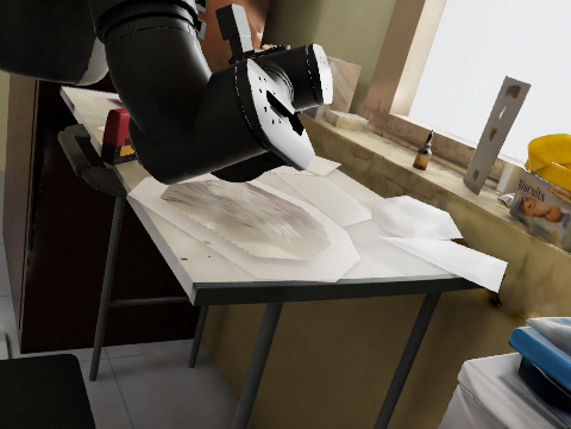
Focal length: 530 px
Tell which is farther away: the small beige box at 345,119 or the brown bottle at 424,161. The more distant is the small beige box.
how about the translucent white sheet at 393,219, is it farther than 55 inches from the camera no
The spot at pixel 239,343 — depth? The camera is 68.0 inches from the spot at pixel 239,343.
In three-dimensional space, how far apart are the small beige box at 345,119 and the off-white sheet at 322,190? ~16.5 inches
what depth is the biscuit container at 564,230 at That's 33.5 inches.
